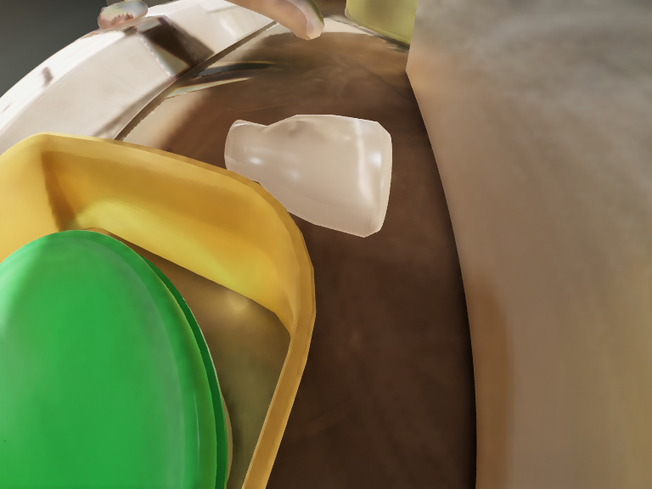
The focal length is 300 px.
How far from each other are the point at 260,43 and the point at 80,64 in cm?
28.8

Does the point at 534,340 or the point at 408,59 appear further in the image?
the point at 408,59

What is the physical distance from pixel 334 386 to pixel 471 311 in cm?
6.5

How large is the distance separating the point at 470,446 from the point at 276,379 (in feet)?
0.265

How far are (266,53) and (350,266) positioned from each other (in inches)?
12.65

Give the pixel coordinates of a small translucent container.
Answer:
(293, 164)

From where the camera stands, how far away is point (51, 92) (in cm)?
10.8

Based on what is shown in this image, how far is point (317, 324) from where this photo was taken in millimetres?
119

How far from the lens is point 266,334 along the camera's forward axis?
0.101 meters

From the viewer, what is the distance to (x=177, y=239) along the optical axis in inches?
3.84

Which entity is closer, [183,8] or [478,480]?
[478,480]

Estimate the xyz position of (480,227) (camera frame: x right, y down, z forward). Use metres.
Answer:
(0.066, -0.007, 0.116)

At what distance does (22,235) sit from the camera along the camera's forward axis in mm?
92

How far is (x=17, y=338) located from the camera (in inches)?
1.59

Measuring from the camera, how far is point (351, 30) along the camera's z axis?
1.351ft

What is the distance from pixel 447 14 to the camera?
0.149 m

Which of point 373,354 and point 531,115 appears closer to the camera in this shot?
point 531,115

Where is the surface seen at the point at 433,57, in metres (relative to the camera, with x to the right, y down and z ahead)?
(0.083, -0.144, 0.189)
